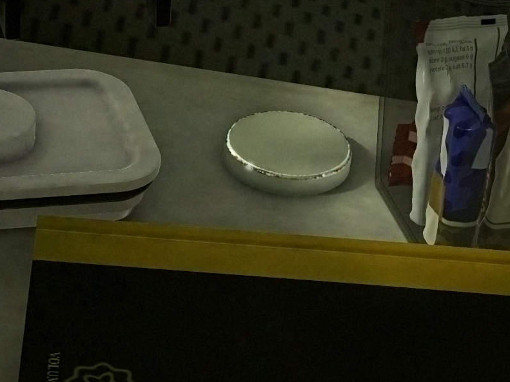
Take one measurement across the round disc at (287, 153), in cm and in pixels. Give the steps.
Real size: about 6.4 cm
Endpoints: (224, 144), (350, 162)
Size in the image = sqrt((350 - 224)^2 + (162 - 144)^2) = 127 px
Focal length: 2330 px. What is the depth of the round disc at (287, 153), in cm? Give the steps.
Depth = focal length * real size / size in the image = 2330 * 6.4 / 127 = 117.4 cm
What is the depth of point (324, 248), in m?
1.032
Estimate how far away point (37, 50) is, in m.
1.246
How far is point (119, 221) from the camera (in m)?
1.031
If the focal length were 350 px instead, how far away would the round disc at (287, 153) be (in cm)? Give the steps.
Depth = focal length * real size / size in the image = 350 * 6.4 / 127 = 17.6 cm
